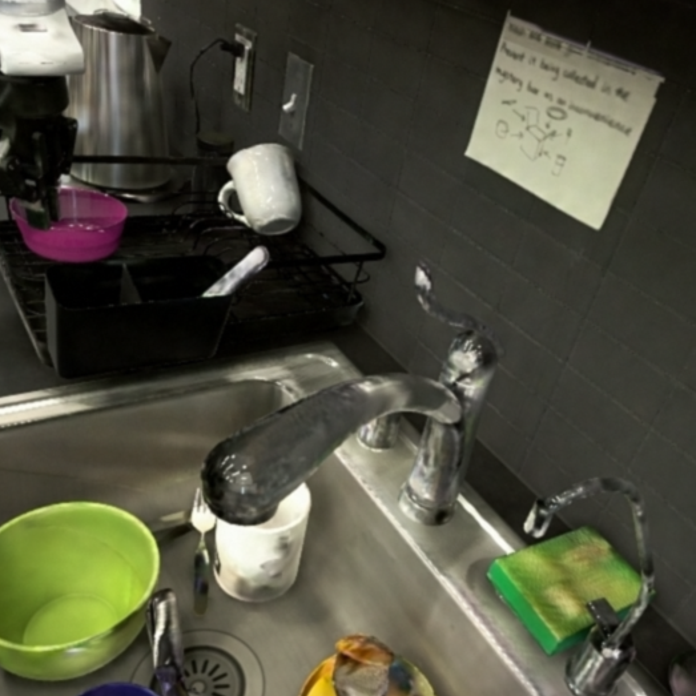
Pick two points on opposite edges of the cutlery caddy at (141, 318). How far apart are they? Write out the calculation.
True size ≈ 10.5 cm
Opposite edges: (138, 258), (145, 367)
Size in the image = √((145 - 138)² + (367 - 258)²) = 109 px
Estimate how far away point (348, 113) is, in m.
0.799
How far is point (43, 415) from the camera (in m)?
0.602
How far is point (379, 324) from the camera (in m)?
0.830
